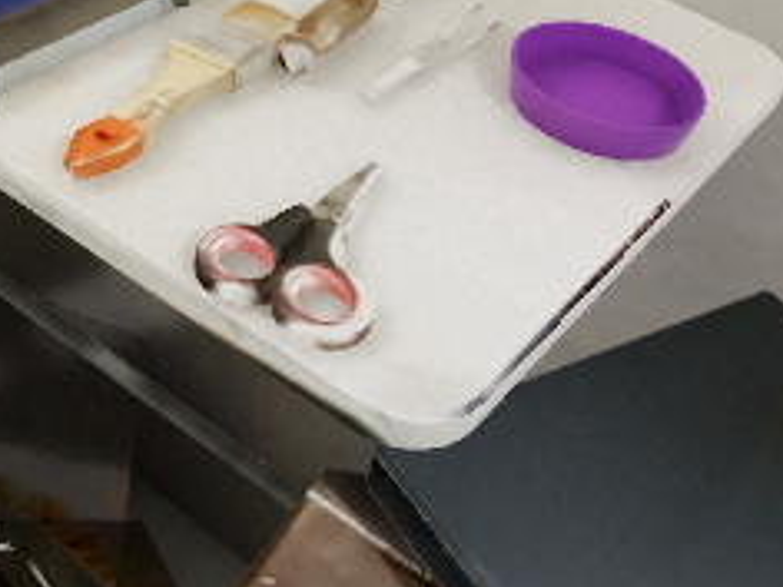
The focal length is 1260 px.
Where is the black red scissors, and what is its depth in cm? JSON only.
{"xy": [283, 237], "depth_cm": 47.9}
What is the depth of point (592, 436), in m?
0.533
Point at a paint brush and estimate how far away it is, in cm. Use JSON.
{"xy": [127, 127], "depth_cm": 51.6}
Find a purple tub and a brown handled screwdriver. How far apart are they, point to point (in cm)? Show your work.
Purple tub: at (552, 87), depth ≈ 62.0 cm
Brown handled screwdriver: at (356, 8), depth ≈ 61.5 cm
Difference in the image plane ≈ 10.4 cm
Depth difference = 62.0 − 61.5 = 0.5 cm
Total distance = √(difference in the image plane² + depth difference²) = √(10.4² + 0.5²) = 10.4 cm
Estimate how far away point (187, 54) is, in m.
0.569
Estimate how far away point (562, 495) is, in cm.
50.3
